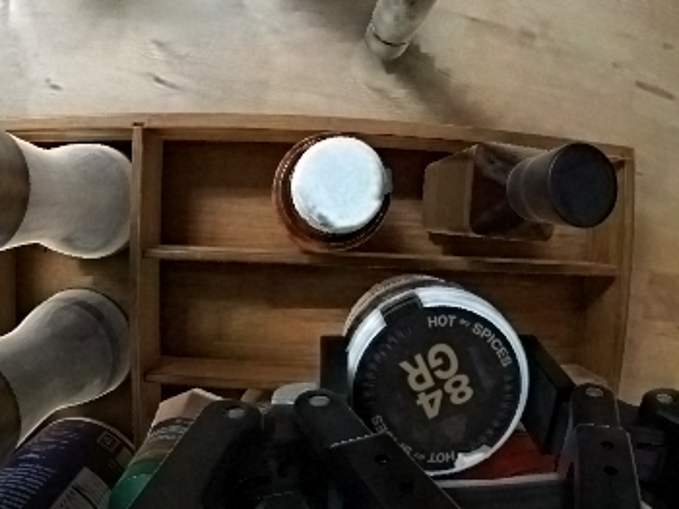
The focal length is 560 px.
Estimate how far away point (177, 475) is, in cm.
9.6
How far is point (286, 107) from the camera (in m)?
0.312
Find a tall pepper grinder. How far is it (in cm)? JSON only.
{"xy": [68, 370], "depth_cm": 23.5}
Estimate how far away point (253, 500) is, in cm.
12.1
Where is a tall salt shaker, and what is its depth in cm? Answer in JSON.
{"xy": [84, 179], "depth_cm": 23.6}
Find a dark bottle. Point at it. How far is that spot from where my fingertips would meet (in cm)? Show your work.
Where the fingertips would meet: pixel (425, 358), depth ≈ 17.3 cm
Dark bottle: pixel (482, 204), depth ≈ 21.1 cm
Ahead = object depth - fingertip depth = 21.1 - 17.3 = 3.8 cm
Right of the fingertips ≈ 3.1 cm
Down from the fingertips ≈ -5.3 cm
Straight-line distance = √(ahead² + right² + down²) = √(3.8² + 3.1² + (-5.3)²) = 7.2 cm
